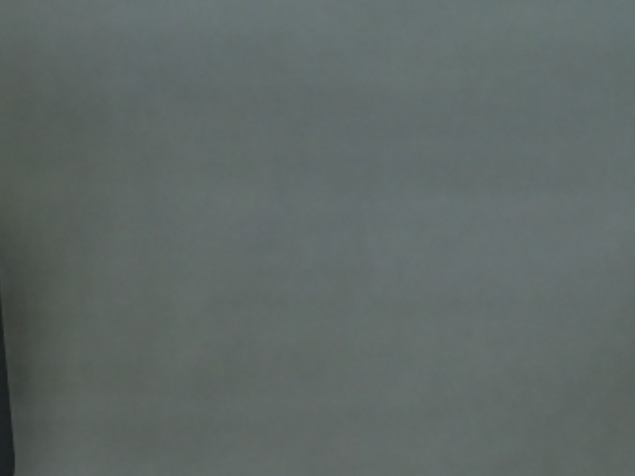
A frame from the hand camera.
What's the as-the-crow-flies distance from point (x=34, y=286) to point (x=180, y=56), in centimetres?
Around 1.7 centimetres, point to point.
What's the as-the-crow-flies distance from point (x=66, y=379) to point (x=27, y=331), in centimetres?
Around 0.4 centimetres, point to point.
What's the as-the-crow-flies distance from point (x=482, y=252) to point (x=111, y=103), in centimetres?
Around 2.3 centimetres, point to point.
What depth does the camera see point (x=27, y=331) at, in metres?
About 0.102 metres.
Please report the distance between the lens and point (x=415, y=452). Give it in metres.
About 0.103 metres.
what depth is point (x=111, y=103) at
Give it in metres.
Somewhere near 0.097 metres.
